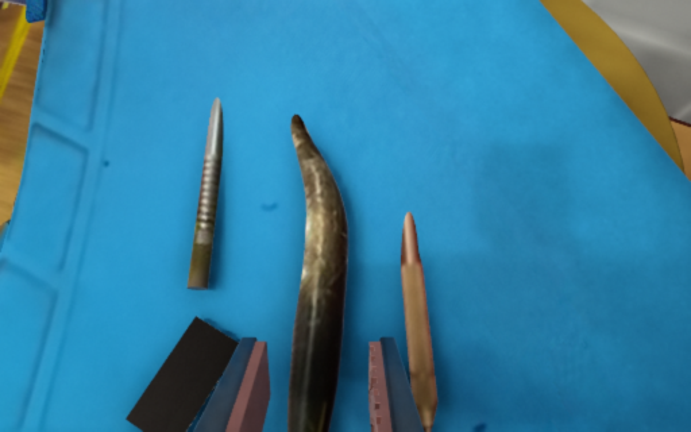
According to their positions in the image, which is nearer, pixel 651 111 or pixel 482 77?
pixel 482 77

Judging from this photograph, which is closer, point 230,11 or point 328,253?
point 328,253

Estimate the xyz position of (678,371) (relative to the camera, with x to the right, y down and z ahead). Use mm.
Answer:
(115, 54, 142)

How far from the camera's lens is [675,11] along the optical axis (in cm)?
23.3

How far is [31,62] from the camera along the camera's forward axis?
0.30 metres

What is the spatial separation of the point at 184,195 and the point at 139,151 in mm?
29

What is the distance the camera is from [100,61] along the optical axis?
18.2 centimetres

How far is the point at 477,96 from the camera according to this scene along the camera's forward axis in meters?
0.17

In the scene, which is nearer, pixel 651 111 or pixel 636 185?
pixel 636 185

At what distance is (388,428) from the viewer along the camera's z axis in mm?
86

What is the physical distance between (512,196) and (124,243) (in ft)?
0.50

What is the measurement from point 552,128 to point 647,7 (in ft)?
0.49

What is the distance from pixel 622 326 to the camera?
14.6 centimetres

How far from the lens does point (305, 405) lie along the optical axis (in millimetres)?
132

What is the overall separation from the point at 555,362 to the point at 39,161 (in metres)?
0.22

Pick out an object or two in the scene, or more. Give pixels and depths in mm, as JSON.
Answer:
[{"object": "dark curved tapered handle", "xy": [313, 393], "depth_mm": 133}]

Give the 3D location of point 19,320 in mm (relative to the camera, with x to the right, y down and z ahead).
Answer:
(-121, 39, 153)

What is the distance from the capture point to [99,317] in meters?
0.15
